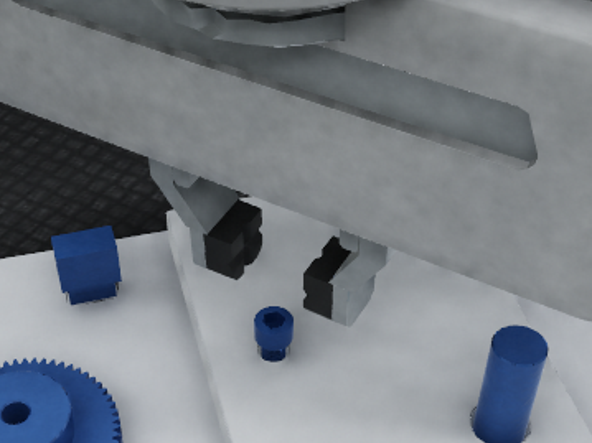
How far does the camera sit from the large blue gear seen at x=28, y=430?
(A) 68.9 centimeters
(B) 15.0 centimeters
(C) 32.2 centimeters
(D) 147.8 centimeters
C
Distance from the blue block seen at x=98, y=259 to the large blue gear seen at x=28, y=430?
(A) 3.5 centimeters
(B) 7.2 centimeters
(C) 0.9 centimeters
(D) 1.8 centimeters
B
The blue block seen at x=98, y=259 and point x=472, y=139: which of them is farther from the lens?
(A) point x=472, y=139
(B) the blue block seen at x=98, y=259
B
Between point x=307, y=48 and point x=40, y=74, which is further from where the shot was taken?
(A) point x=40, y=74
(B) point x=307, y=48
A
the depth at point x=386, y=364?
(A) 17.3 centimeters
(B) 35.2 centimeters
B
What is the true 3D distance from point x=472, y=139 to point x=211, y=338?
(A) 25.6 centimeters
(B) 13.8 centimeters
B
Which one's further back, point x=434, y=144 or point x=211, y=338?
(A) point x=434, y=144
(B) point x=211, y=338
B
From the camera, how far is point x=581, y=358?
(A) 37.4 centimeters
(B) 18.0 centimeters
A
